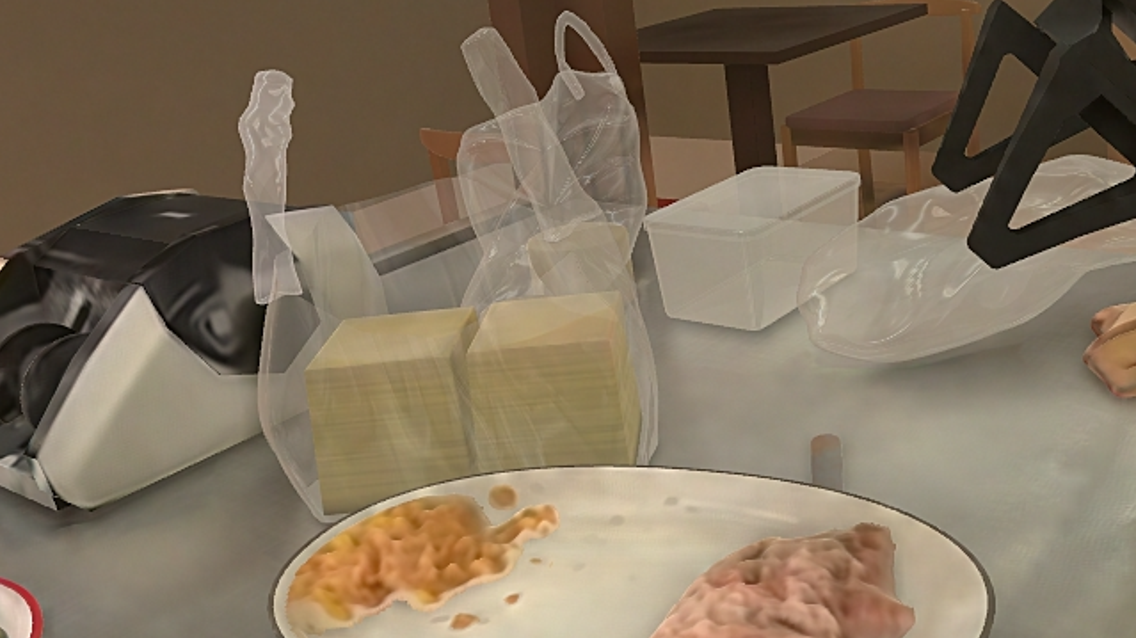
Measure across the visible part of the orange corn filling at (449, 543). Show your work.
Actual span ≈ 13.6 cm
Opposite edges: (285, 607), (551, 504)
Apparent span = √((551 − 285)² + (607 − 504)²) = 285 px
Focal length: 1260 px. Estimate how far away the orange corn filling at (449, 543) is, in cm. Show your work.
Depth = focal length × actual span / apparent span = 1260 × 13.6 / 285 = 60.1 cm
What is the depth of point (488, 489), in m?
0.641
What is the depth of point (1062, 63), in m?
0.411
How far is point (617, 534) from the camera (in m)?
0.613
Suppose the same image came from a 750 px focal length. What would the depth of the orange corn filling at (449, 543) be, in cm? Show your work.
Depth = focal length × actual span / apparent span = 750 × 13.6 / 285 = 35.8 cm
